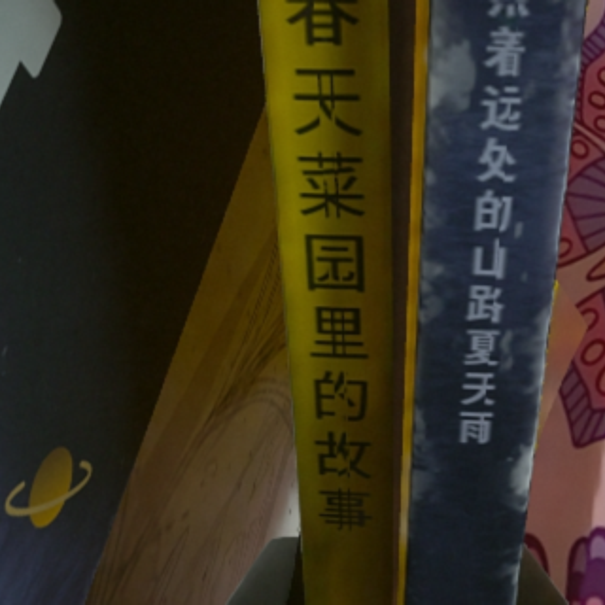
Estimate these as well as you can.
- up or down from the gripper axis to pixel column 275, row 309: down
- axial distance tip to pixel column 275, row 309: 3.4 in
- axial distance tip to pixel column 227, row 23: 1.0 in
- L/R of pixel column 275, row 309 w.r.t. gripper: left
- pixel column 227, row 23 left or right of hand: left
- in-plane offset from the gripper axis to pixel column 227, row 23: left 0.8 in, up 2.6 in
